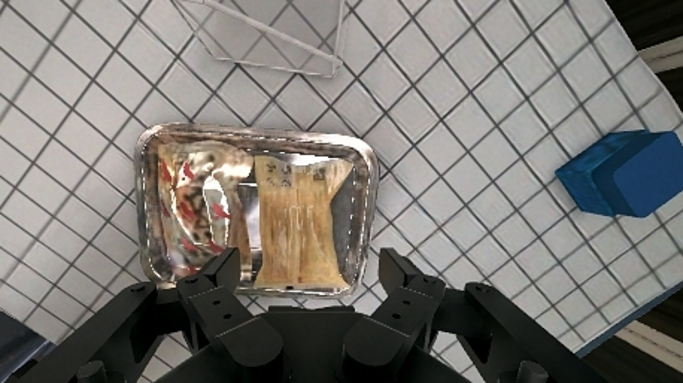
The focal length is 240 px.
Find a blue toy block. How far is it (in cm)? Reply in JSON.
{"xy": [627, 157], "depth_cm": 22.3}
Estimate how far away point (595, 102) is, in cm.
25.6
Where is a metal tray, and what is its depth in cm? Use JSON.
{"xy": [348, 198], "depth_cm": 27.0}
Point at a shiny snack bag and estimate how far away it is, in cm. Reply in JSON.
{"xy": [196, 194], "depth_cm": 24.2}
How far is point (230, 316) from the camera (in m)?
0.072
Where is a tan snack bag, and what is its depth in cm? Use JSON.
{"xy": [297, 263], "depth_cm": 25.4}
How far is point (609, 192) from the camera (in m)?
0.237
